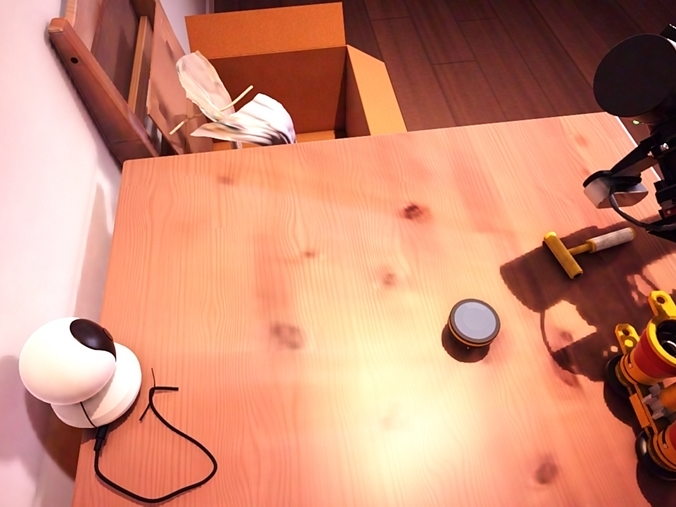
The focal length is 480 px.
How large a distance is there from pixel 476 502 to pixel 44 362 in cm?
39.4

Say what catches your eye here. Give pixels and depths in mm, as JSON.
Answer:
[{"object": "ring bridge", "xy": [661, 314], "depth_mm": 437}, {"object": "yellow bracket", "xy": [656, 424], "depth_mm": 449}]

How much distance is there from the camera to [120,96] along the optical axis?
0.685 metres

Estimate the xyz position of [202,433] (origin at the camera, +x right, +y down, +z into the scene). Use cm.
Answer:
(-13.4, 17.7, 47.5)

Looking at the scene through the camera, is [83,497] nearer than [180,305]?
Yes

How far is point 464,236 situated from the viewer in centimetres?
60.8

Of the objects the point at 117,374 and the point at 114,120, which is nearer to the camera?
the point at 117,374

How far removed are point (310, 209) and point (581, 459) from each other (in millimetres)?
406

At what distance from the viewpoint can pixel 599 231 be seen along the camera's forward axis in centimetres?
61.2

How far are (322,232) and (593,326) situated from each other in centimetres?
33.0

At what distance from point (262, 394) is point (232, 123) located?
17.18 inches

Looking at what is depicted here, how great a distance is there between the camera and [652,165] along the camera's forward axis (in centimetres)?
46.1

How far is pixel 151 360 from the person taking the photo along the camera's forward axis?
1.696 feet

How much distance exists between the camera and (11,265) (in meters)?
0.452

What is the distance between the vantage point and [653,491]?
44.6 centimetres

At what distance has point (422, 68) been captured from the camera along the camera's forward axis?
200.6 centimetres

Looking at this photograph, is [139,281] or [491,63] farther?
[491,63]

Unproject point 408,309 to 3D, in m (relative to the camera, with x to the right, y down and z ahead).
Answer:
(0.081, 0.064, 0.551)
